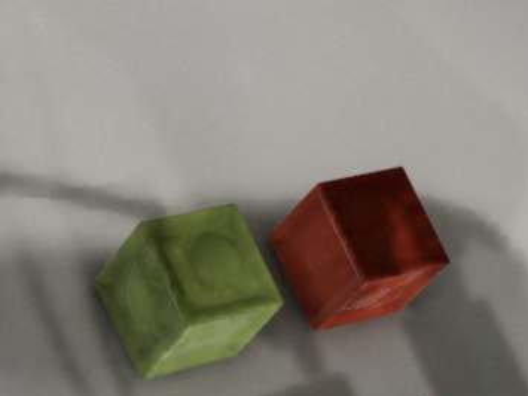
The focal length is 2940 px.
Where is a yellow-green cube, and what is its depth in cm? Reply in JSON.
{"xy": [194, 301], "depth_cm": 131.1}
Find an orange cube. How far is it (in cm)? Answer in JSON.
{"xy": [365, 265], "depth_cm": 137.0}
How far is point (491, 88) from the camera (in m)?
1.54
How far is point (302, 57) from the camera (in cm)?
148.3
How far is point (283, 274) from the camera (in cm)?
141.1
